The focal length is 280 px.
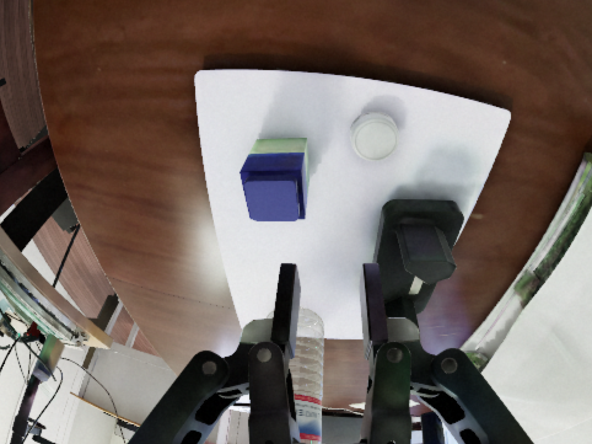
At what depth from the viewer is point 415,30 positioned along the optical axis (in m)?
0.120

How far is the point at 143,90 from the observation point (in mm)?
158

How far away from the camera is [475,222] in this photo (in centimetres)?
20.2

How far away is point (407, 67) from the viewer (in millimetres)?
135

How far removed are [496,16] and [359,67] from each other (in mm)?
93

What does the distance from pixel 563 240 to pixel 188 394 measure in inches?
11.96

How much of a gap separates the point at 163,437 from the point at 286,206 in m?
0.117

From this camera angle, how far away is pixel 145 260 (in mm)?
279

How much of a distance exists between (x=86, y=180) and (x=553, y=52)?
1.267 ft

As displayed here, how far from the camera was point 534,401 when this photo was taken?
222mm

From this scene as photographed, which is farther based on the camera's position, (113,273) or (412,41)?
(113,273)

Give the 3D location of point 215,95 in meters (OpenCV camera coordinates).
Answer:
(-0.049, -0.074, 0.152)

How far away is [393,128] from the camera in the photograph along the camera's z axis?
0.469 ft

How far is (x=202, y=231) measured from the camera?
0.239m

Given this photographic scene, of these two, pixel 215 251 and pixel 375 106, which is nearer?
pixel 375 106

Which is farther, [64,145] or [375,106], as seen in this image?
[64,145]

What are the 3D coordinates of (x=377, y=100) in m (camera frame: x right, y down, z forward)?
(0.045, -0.069, 0.144)
